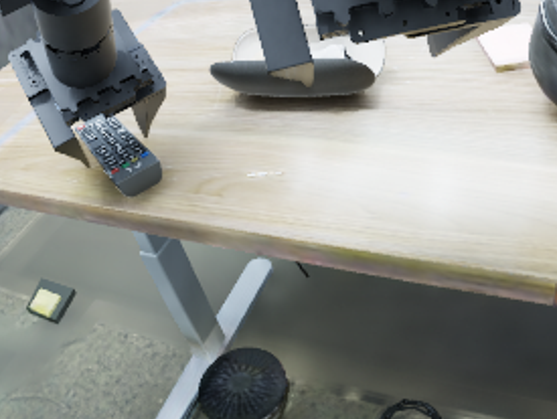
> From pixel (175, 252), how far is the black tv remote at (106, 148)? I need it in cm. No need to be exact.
73 centimeters.
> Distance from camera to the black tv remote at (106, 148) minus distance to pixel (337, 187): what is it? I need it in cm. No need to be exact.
10 centimeters.
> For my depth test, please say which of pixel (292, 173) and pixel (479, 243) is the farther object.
Pixel (292, 173).
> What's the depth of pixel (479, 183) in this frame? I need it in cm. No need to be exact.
45 centimeters.
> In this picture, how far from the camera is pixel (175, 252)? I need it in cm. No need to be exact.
129 centimeters.
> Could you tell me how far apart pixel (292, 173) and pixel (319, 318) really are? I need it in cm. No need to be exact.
107 centimeters.
